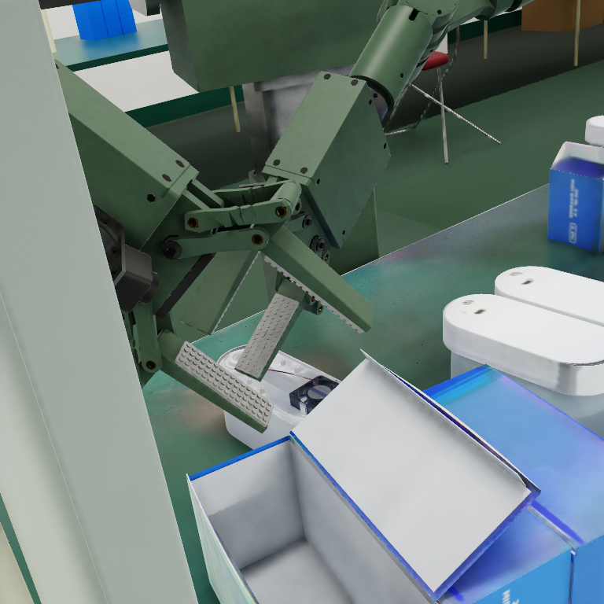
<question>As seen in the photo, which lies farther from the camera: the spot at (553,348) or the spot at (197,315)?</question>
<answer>the spot at (553,348)</answer>
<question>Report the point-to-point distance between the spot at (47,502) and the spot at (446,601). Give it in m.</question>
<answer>0.218 metres</answer>
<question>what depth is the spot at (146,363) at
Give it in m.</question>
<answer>0.419 metres</answer>
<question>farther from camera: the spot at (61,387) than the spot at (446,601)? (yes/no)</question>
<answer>no</answer>
